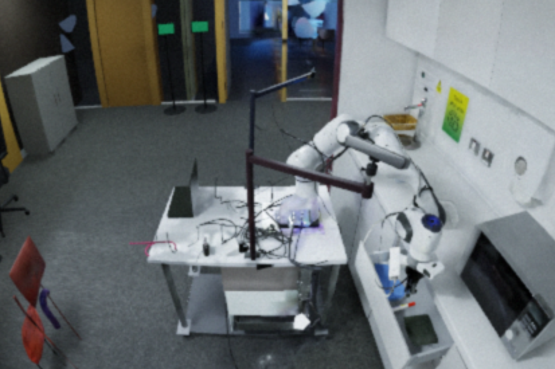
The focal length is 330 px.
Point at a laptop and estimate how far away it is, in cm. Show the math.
Position in the image: (180, 204)
Edge pixels: (179, 218), (195, 158)
Apparent size = √((195 − 179)² + (218 − 158)²) = 62 px
Physical size ≈ 33.3 cm
Depth = focal length × physical size / apparent size = 330 × 33.3 / 62 = 177.2 cm
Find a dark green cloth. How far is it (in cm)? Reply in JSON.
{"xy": [418, 334], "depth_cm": 105.9}
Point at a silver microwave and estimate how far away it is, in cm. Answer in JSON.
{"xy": [523, 287], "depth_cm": 74.3}
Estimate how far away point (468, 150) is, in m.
1.677
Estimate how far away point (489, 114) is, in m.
1.476
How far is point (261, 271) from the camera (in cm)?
149.3
